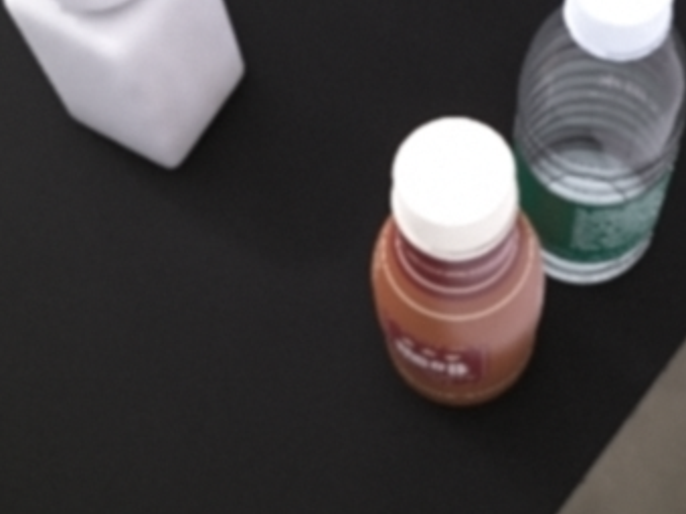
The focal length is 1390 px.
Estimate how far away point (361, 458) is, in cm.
53.3
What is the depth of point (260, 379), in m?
0.55
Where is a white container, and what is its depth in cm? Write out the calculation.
Location: (162, 92)
Edges: (52, 81), (228, 19)
Span in pixels = sqrt((228 - 52)^2 + (81 - 19)^2) = 187 px
Real span: about 7.5 cm
Depth = focal length * real span / span in pixels = 1390 * 7.5 / 187 = 55.7 cm
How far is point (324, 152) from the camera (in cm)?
59.0
